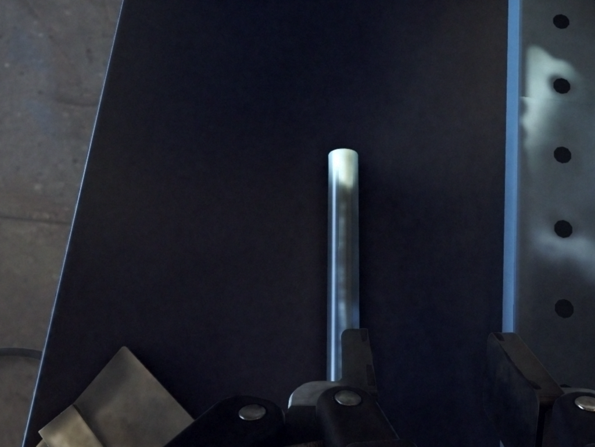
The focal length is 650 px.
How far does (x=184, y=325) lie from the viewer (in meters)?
0.209

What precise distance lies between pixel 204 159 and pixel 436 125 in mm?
82

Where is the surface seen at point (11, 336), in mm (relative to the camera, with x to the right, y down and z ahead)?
(-433, 171, 990)

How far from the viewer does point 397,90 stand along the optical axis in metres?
0.235

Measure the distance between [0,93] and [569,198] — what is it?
1099 mm

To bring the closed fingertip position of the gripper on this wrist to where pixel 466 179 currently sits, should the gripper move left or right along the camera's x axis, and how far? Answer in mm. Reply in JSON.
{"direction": "right", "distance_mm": 25}

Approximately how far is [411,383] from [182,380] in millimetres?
71

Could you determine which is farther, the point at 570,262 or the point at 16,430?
the point at 16,430

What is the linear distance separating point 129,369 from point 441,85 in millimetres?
144

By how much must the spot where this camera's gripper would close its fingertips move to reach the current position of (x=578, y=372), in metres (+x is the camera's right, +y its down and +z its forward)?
(0.050, 0.007, 0.023)

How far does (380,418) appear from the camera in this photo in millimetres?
118

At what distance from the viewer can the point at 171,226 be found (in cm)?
21.8

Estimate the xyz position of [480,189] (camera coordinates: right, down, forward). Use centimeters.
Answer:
(6.3, -1.2, 22.4)

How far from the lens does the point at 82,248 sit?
0.707ft

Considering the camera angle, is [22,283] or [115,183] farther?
[22,283]

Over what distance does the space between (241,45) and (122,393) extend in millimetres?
128

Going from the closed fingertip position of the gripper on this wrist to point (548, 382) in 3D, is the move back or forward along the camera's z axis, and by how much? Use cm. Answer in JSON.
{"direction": "back", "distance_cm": 3.3}

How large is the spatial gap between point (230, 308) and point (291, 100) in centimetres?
7.7

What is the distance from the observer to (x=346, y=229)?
208 mm

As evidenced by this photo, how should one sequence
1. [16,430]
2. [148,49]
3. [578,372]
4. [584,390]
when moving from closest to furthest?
[584,390] < [578,372] < [148,49] < [16,430]

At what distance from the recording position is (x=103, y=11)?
1.163 m

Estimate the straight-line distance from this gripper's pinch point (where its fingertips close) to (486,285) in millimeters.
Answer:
55

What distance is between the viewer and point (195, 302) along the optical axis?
0.211 meters

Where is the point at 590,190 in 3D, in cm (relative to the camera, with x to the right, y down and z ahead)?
(9.5, -1.1, 21.2)

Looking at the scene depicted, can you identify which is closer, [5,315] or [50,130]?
[5,315]

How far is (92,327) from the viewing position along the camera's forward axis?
208mm

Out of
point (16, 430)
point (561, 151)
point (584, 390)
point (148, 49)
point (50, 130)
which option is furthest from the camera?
point (50, 130)
